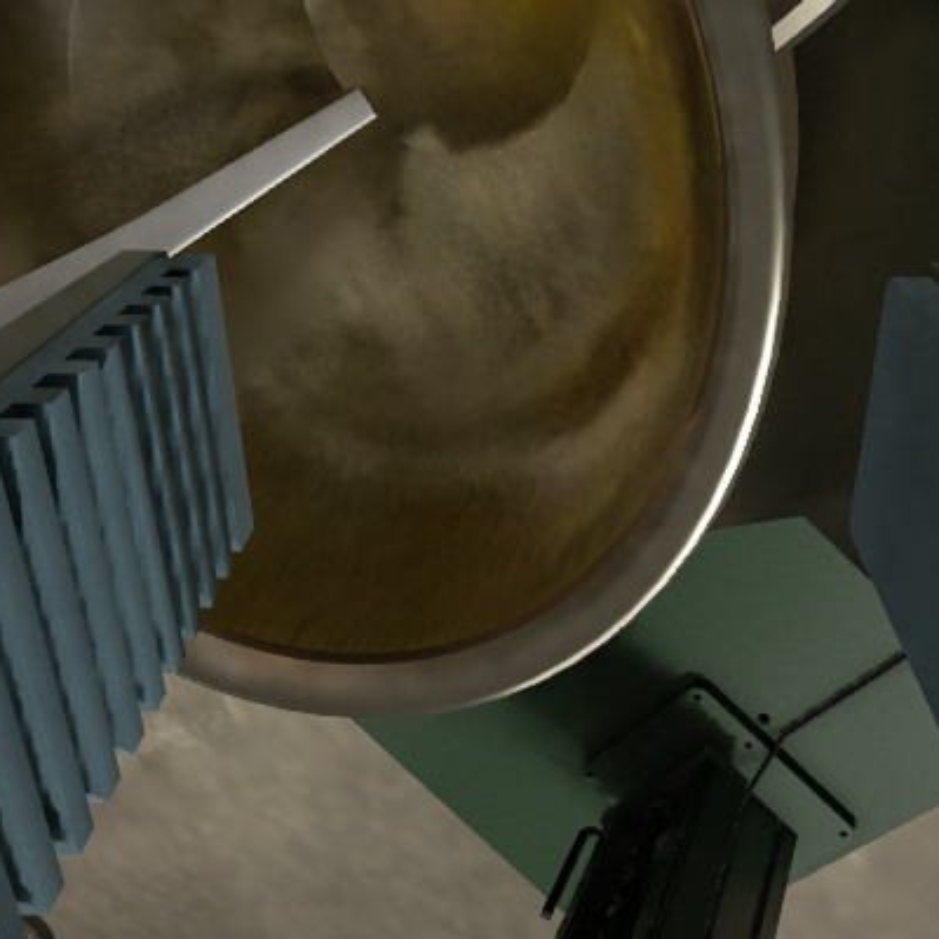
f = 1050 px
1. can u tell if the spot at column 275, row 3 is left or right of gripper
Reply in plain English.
To bring the tool in line with the spot at column 275, row 3, nudge it left.
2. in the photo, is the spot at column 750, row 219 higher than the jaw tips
Yes.
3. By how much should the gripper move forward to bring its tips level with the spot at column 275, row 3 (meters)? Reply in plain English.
The forward distance from the fingertips along the gripper's pointing direction to the spot at column 275, row 3 is 0.176 m.
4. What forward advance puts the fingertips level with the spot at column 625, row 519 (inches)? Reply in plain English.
The approach depth from the fingertips to the spot at column 625, row 519 is about 3.4 in.
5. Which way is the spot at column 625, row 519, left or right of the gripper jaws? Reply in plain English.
To grasp the spot at column 625, row 519, the jaws have to slide right.
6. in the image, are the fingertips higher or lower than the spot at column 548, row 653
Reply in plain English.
The fingertips are higher in the image.
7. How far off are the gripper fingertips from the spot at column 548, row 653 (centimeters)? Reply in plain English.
The gap from the gripper tips to the spot at column 548, row 653 is around 11.7 cm.
